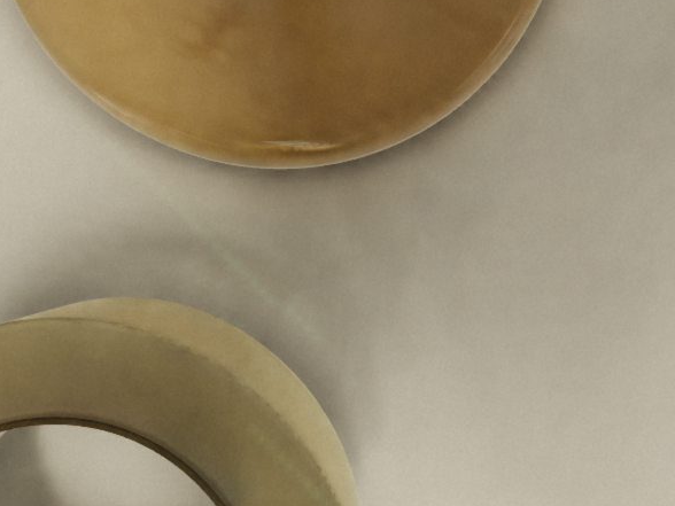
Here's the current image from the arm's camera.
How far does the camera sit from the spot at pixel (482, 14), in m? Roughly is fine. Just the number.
0.11

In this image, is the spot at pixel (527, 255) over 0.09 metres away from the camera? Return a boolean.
True

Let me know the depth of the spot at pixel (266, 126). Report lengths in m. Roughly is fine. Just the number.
0.12

